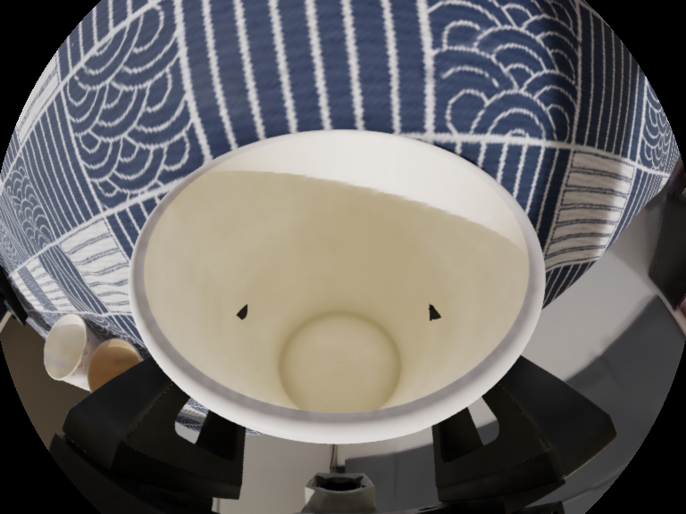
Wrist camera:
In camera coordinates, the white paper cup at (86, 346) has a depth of 124 mm.
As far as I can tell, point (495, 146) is 72 mm from the camera.
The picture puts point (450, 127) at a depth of 68 mm.
